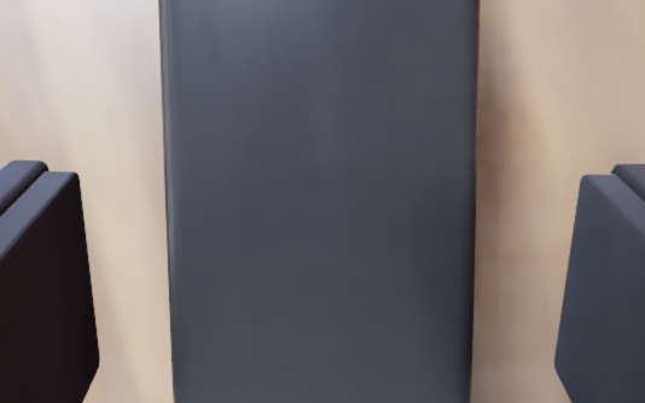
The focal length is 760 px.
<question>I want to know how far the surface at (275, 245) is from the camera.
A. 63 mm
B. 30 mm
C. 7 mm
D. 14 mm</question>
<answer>A</answer>
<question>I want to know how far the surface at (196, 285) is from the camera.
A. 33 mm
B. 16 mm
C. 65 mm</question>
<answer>C</answer>
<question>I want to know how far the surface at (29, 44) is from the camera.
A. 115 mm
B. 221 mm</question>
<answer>A</answer>
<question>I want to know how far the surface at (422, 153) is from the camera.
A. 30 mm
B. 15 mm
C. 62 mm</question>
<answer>C</answer>
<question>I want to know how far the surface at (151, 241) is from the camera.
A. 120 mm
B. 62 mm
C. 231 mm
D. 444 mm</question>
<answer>A</answer>
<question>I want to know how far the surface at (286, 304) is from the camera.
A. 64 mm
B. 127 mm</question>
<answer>A</answer>
